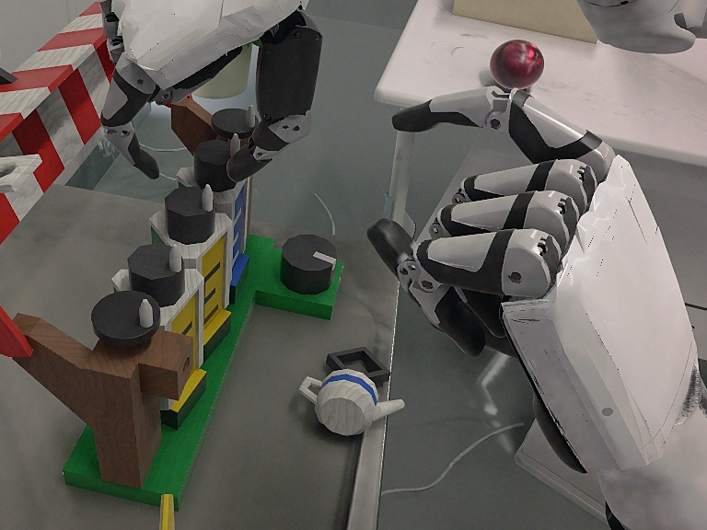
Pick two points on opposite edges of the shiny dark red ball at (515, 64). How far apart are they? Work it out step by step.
True size ≈ 7.0 cm
Edges: (489, 64), (543, 64)
Size in the image = 543 - 489 = 54 px
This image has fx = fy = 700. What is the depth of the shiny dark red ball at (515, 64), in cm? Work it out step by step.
Depth = focal length · true size / size in the image = 700 · 7.0 / 54 = 90.7 cm
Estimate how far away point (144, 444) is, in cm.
39.1
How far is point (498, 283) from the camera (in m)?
0.21
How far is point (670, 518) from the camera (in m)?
0.24
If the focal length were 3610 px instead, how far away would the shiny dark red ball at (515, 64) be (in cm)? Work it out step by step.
Depth = focal length · true size / size in the image = 3610 · 7.0 / 54 = 468.0 cm
